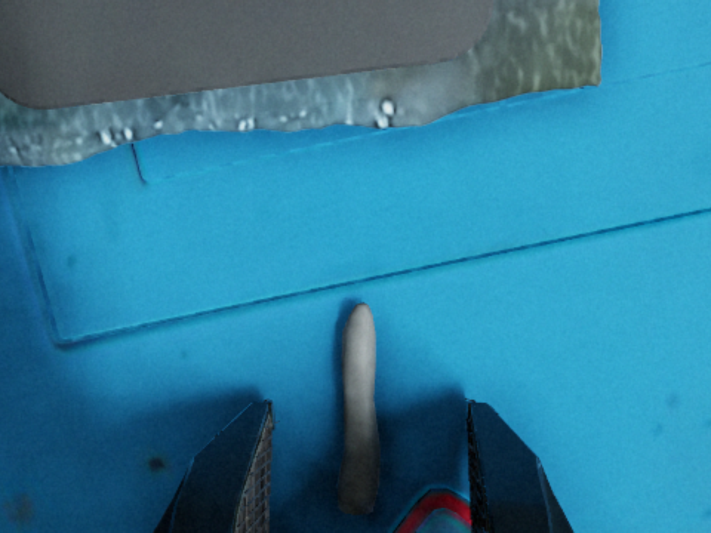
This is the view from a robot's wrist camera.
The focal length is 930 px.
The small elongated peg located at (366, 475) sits 5.6 in from the camera.
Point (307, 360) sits 5.7 in from the camera.
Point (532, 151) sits 5.5 in from the camera.
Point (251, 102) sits 5.1 in from the camera.
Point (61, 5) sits 5.0 in from the camera.
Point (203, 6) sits 4.9 in from the camera.
